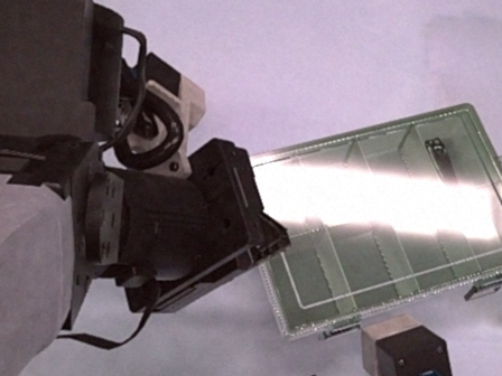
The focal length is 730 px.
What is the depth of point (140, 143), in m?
0.418
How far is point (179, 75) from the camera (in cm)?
45.8
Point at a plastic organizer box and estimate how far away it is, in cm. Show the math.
Location: (390, 205)
Endpoints: (368, 126), (412, 302)
Size in pixels = sqrt((412 - 368)^2 + (302 - 126)^2) = 181 px
Physical size: about 13.5 cm
Depth = focal length * physical size / size in pixels = 730 * 13.5 / 181 = 54.4 cm
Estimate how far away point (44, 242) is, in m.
0.214
